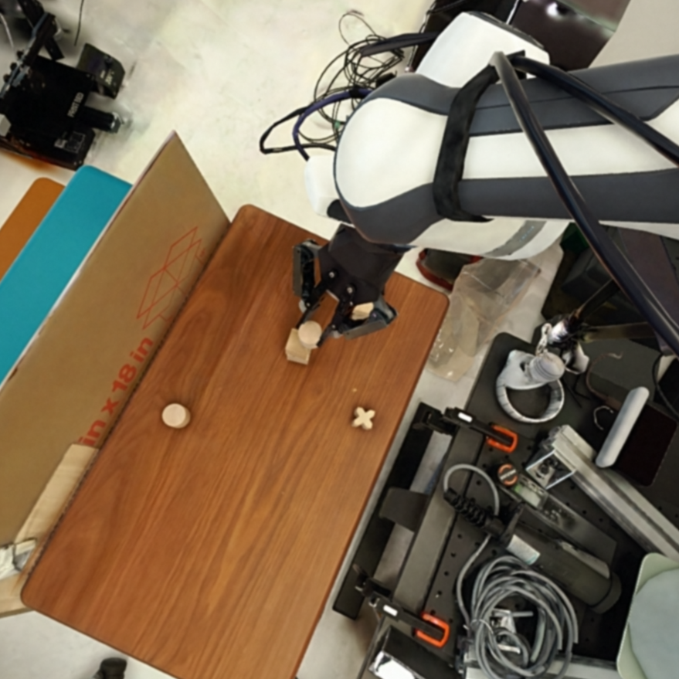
[request] Next, the distance between the surface at (339, 186) and the coiled grey cable at (494, 593). Use cm. Round it. Write numbers in words.
[reply] Fifty-four centimetres
[request] Next, the distance between the grey chair at (110, 671) and the surface at (461, 242). Use cm. Round it. Write numbers in words.
[reply] One hundred thirty-four centimetres
[request] Next, the distance between the surface at (356, 267) and the surface at (676, 678). Use cm. Round it. Write numbers in words.
[reply] Fifty-eight centimetres
[request] Next, the distance between the surface at (344, 256) and the surface at (2, 337). Use cm. Round it. Write numbers in words.
[reply] Forty-nine centimetres
[request] What depth does the camera see the surface at (461, 242) at (cm)? Round it. Write numbers in words.
[reply] Thirty-two centimetres
[request] Estimate the distance between the camera and the grey chair at (110, 671). Use cm. Round it. Write numbers in words.
[reply] One hundred thirteen centimetres
[request] Of the coiled grey cable at (494, 593) and the surface at (339, 186), which lies nearer to the camera?
[reply] The surface at (339, 186)
